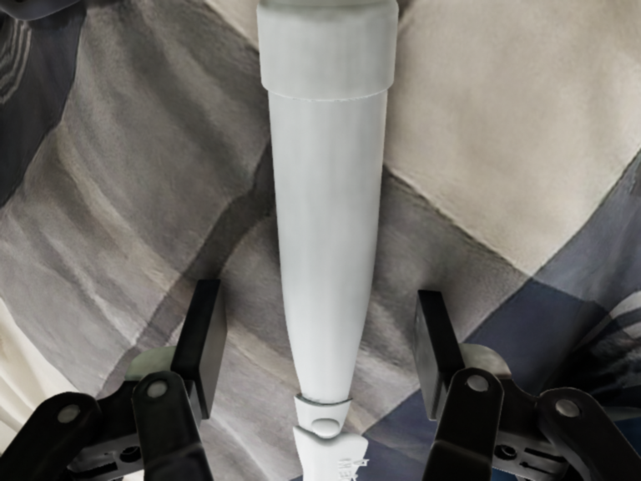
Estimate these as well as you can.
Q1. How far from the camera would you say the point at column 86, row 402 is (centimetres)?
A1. 10.7cm

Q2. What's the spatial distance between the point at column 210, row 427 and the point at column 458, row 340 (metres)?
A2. 0.105m

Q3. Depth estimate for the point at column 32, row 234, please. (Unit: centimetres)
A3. 17.1cm

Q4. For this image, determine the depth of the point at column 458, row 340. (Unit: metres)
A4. 0.149m

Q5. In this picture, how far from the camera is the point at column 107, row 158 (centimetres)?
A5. 15.0cm

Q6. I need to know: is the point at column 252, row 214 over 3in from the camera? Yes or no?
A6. yes

